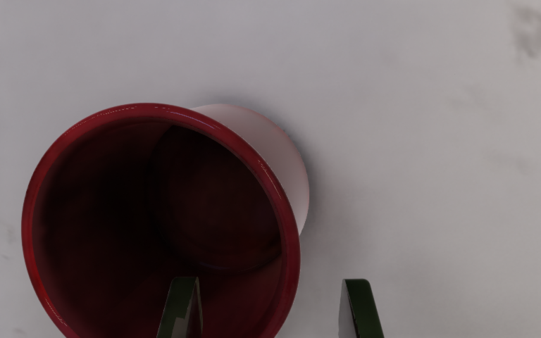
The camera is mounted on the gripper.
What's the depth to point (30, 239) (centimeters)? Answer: 17.3
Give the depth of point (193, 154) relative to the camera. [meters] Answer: 0.248
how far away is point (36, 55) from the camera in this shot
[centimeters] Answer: 25.6
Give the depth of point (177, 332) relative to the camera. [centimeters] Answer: 12.2
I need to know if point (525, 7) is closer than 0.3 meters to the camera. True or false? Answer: true
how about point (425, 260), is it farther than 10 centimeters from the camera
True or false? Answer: true
